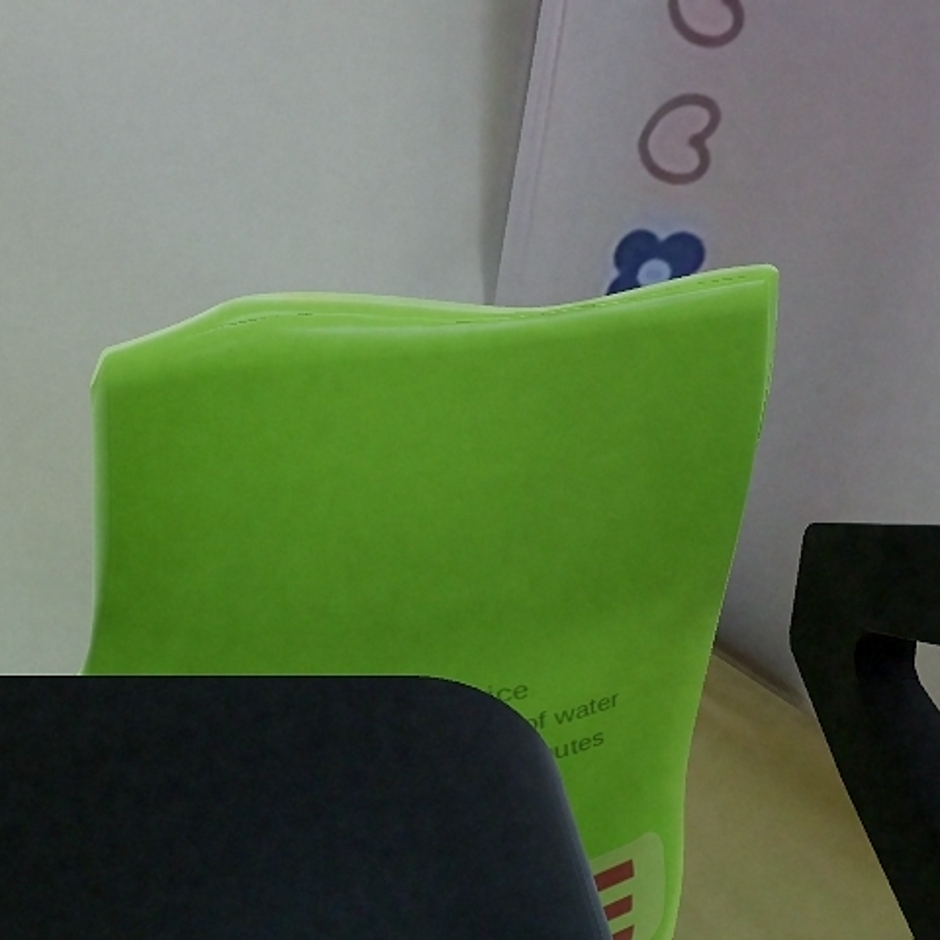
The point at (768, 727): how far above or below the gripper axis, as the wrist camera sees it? down by 154 mm
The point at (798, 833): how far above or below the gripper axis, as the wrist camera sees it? down by 165 mm
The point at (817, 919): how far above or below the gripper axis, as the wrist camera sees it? down by 173 mm
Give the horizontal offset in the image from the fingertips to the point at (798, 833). right by 135 mm
